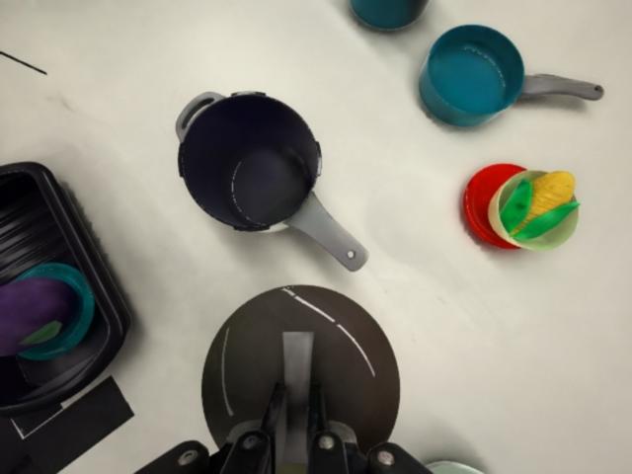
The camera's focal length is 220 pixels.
If I'm looking through this camera, how far away is the black pot seen at (x=238, y=169), in centimetres? A rough figure will do. Tell me briefly. -> Somewhere near 27 cm.
If I'm looking through this camera, how far away is the purple toy seen at (x=43, y=317), in centimetres? A rough figure will do. Tell me briefly. -> Somewhere near 20 cm.
If I'm looking through this camera, how far away is the teal frying pan seen at (x=479, y=57), in centimetres? A rough figure will do. Tell me briefly. -> Somewhere near 29 cm.
If I'm looking through this camera, how far away is pixel (x=526, y=408), in centimetres? A rough figure will do. Tell me briefly. -> Somewhere near 24 cm.
If I'm looking through this camera, how far away is pixel (x=2, y=99), in centimetres? A rough figure will do. Tell me briefly. -> Somewhere near 28 cm.
If I'm looking through this camera, how far away is pixel (x=409, y=235), in centimetres? A rough figure will do. Tell me briefly. -> Somewhere near 26 cm.
Guess how far pixel (x=222, y=99) is from the lens. In centimetres, please. A rough figure will do. Tell me briefly. -> Maybe 19 cm.
